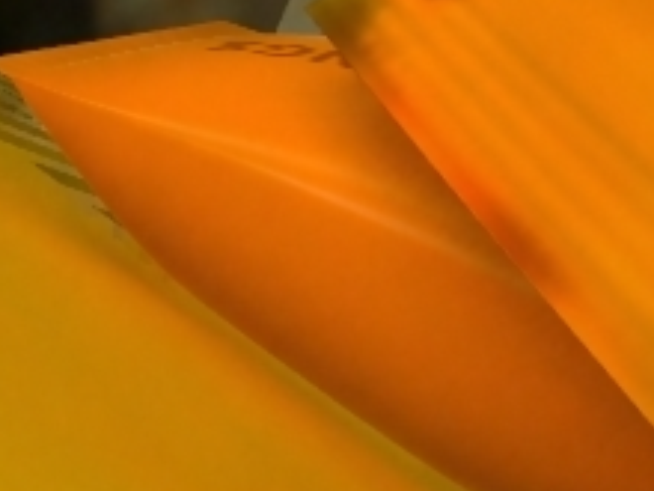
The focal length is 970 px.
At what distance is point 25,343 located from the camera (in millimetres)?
69

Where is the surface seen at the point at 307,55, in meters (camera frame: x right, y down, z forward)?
(-0.002, -0.022, 0.110)

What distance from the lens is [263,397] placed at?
0.310 feet

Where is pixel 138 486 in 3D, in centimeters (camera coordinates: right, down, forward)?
(-1.1, 1.5, 5.8)

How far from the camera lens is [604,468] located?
0.090 metres

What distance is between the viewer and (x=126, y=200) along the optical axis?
4.53 inches

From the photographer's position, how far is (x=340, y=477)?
3.35 inches

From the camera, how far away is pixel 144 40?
0.440ft

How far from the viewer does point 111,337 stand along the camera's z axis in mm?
83

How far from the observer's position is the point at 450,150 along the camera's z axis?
75mm

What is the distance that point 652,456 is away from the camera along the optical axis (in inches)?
3.41
